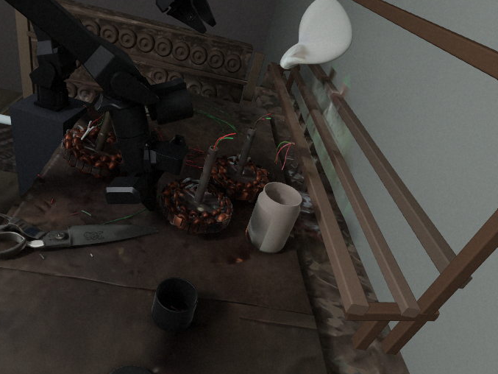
Could you tell me the width of the dark grey container near (180, 294) in mm? Answer in JSON. Answer: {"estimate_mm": 57}
I'm wondering whether the off-white jar near (267, 222) is less wide than 100 mm. Answer in JSON. Answer: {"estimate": true}
How much does the off-white jar near (267, 222) measure along its longest side in mm? Answer in JSON. Answer: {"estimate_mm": 127}
Who is nearer to the camera, the dark grey container near (180, 294) or the stator near (194, 205)? Answer in JSON. Answer: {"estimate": "dark grey container"}
